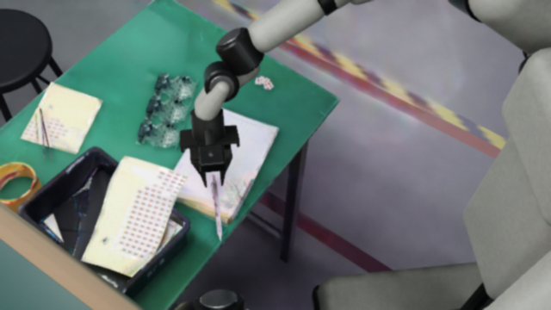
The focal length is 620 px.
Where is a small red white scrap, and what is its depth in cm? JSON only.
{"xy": [263, 80], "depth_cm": 130.5}
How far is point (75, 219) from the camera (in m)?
1.115
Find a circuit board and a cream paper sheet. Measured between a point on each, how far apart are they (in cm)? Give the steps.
Circuit board: at (176, 113), depth ≈ 124.9 cm
Cream paper sheet: at (143, 196), depth ≈ 107.0 cm
Gap in the image plane ≈ 15.8 cm
Depth gap = 124.9 − 107.0 = 17.9 cm
Straight-line distance = √(gap in the image plane² + depth gap²) = √(15.8² + 17.9²) = 23.9 cm
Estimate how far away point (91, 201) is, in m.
1.134
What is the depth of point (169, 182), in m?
1.081
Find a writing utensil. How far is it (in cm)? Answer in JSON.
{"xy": [214, 198], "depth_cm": 113.4}
